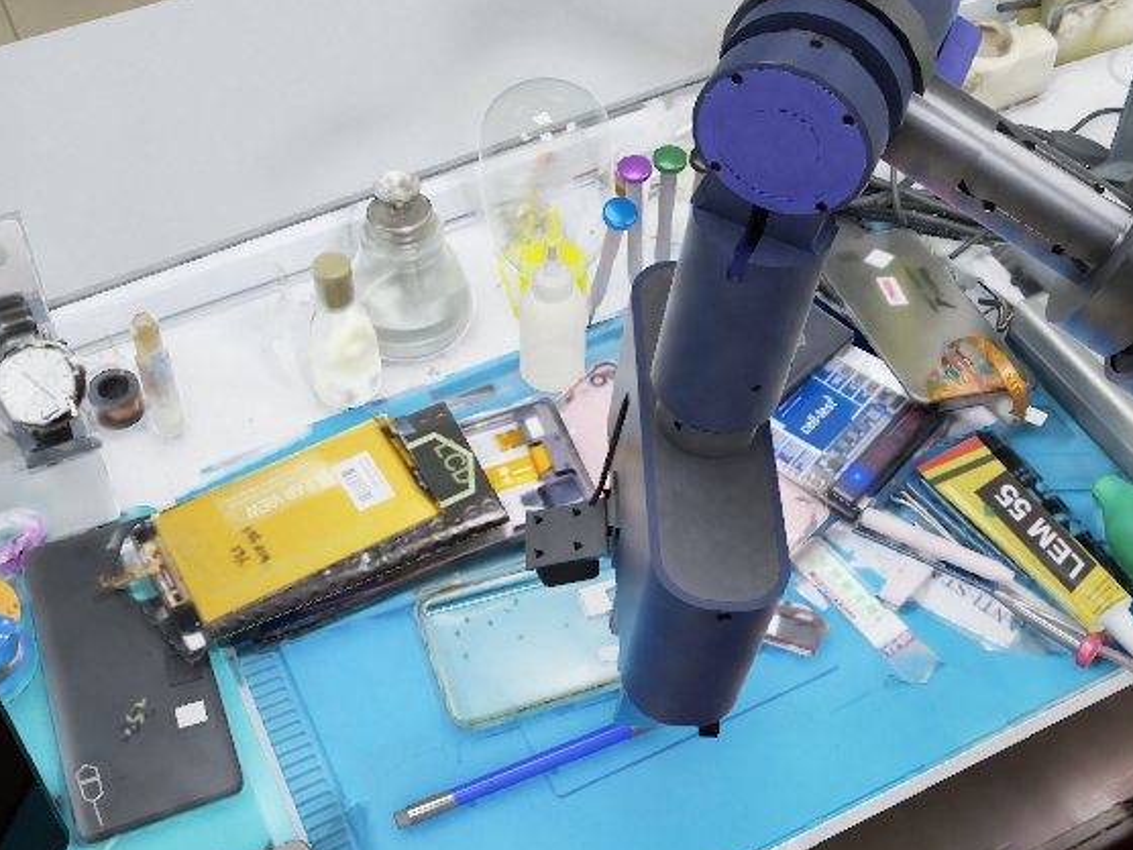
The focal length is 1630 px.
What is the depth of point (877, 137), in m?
0.48
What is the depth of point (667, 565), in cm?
54.9
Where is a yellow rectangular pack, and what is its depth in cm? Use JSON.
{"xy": [267, 510], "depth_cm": 82.0}
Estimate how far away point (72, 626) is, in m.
0.79
